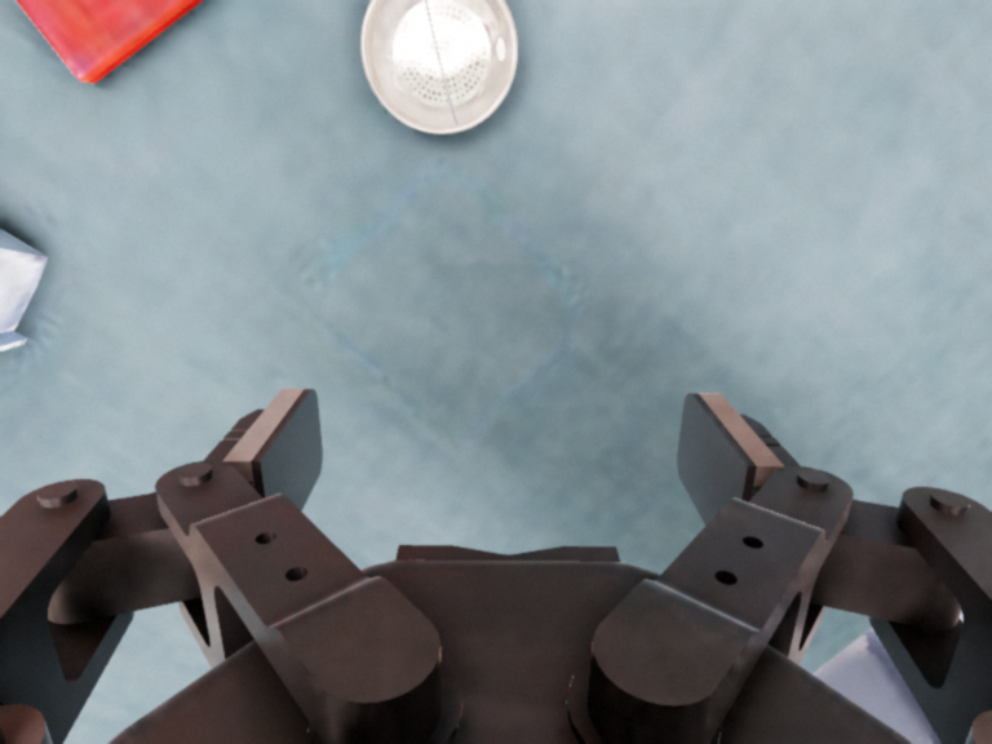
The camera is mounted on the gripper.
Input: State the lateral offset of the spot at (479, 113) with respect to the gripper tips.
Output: 0.6cm left
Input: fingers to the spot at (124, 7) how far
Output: around 18.3cm
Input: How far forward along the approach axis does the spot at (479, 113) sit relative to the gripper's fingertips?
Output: around 10.0cm
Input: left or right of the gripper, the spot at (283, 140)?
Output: left
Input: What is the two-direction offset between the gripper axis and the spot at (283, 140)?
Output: 7.8cm left, 6.3cm up
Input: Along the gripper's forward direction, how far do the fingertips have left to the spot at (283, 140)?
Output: around 10.5cm
